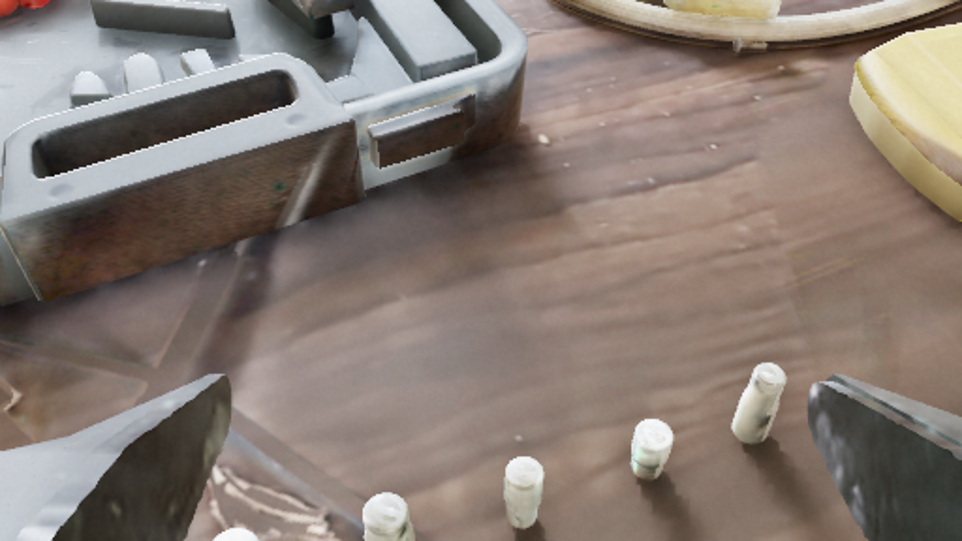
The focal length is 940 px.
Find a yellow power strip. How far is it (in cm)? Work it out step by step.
Location: (900, 141)
Endpoints: (888, 160), (936, 114)
Size in pixels = √((936 − 888)² + (160 − 114)²) = 66 px
Actual size ≈ 1.9 cm
Depth = focal length × actual size / size in pixels = 940 × 1.9 / 66 = 27.1 cm
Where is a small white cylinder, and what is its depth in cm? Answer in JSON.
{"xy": [763, 412], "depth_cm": 21.1}
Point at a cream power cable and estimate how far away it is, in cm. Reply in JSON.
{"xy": [859, 23], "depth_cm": 32.8}
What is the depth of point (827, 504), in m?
0.210
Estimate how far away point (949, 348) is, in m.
0.239
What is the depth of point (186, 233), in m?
0.254
